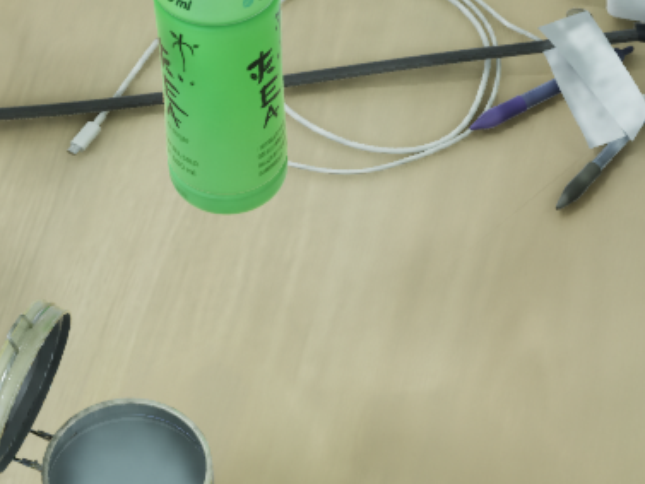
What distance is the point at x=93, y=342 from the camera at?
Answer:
4.8ft
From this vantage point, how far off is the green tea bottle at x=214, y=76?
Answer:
3.9ft
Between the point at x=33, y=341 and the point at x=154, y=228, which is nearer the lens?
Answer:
The point at x=33, y=341
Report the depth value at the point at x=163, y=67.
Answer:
4.0ft
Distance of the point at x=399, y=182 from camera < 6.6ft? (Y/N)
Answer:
Y
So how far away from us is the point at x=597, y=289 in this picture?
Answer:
4.9ft
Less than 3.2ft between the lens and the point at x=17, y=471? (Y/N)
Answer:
N
